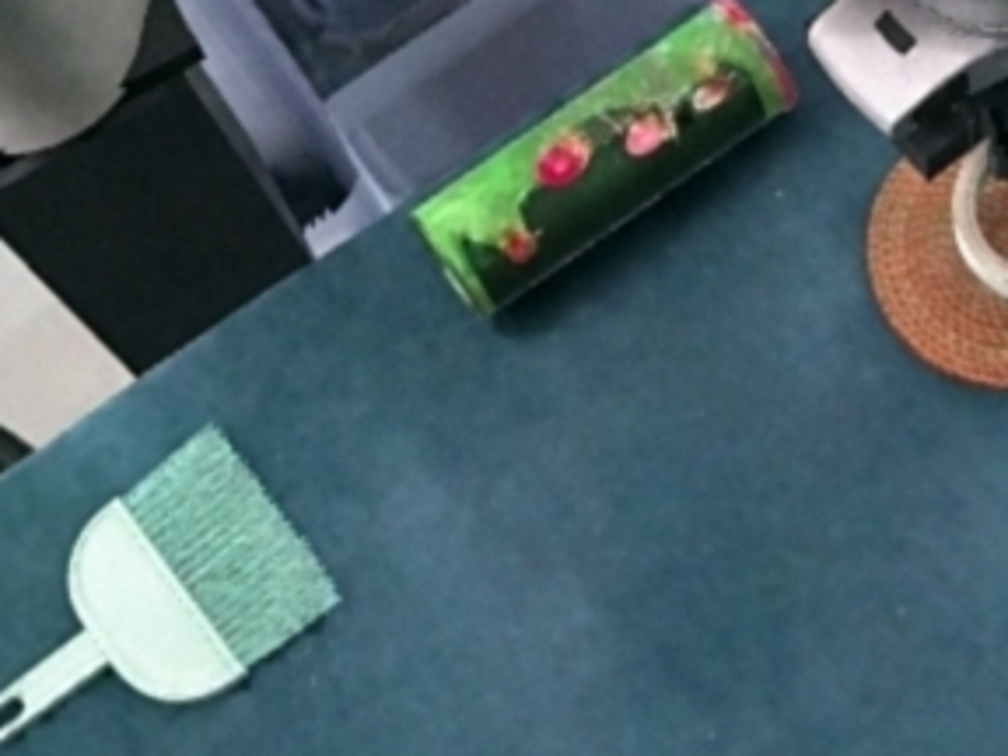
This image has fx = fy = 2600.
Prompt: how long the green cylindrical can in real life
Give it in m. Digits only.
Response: 0.2

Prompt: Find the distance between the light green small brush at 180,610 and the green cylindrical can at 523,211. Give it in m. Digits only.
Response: 0.3

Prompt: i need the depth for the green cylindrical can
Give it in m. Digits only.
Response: 1.3

